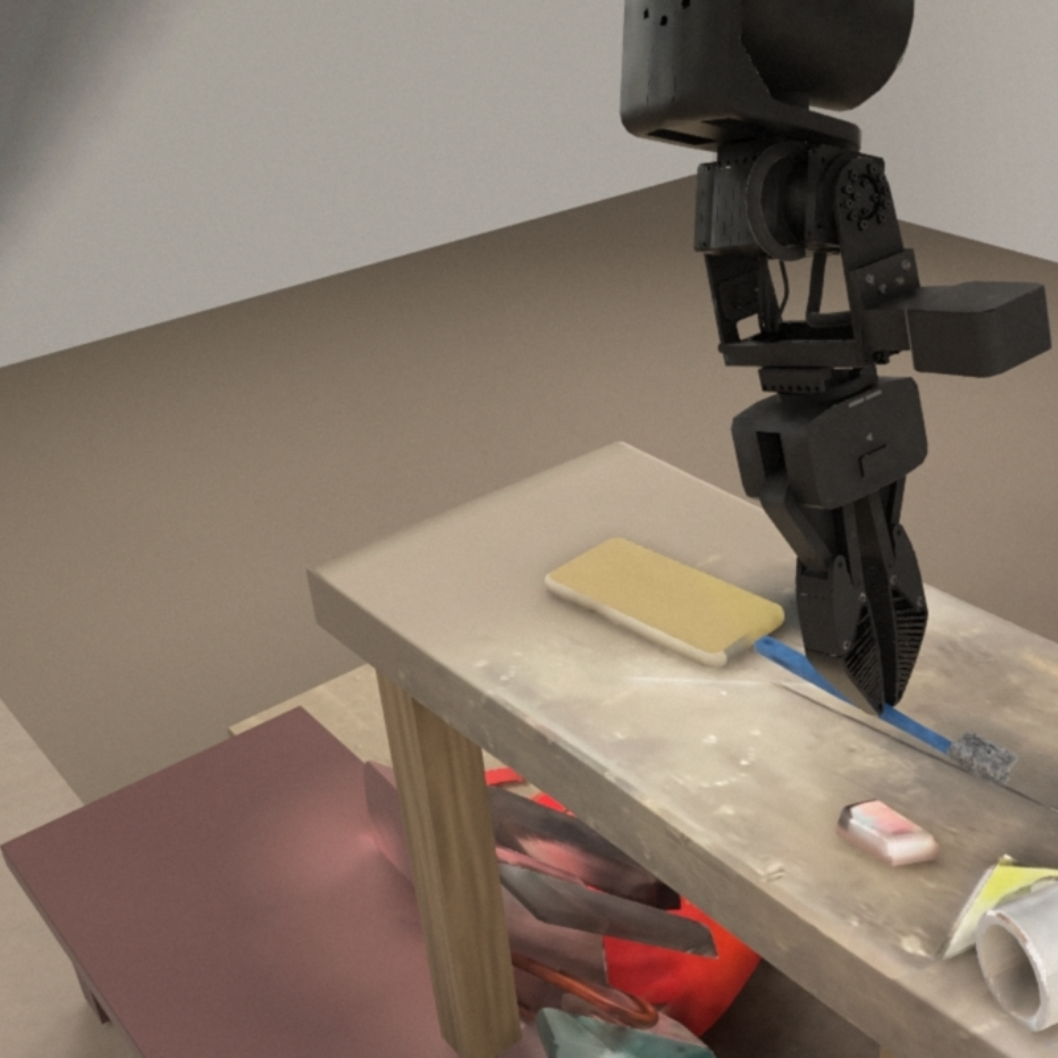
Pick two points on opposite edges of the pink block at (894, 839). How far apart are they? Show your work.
Physical size ≈ 4.8 cm
Opposite edges: (842, 808), (928, 859)
Apparent size = √((928 − 842)² + (859 − 808)²) = 100 px
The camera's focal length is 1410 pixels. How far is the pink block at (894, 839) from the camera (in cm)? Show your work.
Distance = focal length × physical size ÷ apparent size = 1410 × 4.8 ÷ 100 = 67.7 cm
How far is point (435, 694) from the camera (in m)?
0.870
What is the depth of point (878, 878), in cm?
68.0
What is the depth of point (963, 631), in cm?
86.2
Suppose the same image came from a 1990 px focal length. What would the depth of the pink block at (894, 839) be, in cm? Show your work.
Distance = focal length × physical size ÷ apparent size = 1990 × 4.8 ÷ 100 = 95.5 cm
